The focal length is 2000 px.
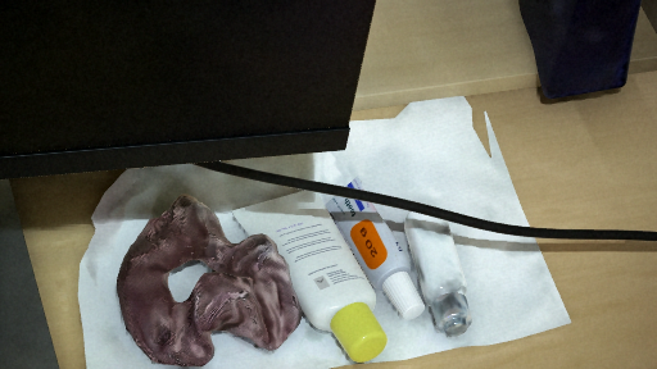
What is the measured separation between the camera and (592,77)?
4.043ft

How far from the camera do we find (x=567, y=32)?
47.52 inches

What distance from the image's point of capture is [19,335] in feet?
3.522

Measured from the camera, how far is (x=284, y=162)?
3.898 feet

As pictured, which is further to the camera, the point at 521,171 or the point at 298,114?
the point at 521,171

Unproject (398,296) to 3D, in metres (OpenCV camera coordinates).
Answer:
(0.039, 0.063, 1.118)

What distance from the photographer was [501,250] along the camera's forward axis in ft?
3.831

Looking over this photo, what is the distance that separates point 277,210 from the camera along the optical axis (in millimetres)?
1152

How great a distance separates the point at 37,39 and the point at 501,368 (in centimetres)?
36.5

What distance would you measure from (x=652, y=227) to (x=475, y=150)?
11.6 cm

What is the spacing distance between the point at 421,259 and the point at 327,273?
0.191ft

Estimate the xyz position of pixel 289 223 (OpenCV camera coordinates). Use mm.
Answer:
(-22, 22, 1142)

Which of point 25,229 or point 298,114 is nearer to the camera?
point 298,114

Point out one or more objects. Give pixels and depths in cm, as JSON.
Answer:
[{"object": "purple scrunchie", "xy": [176, 335], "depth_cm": 107.6}]

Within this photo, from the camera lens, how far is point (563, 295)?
3.792 ft

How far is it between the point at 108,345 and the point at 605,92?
37.6 centimetres

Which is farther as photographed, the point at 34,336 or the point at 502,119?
the point at 502,119

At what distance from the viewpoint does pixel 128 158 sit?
0.951 m
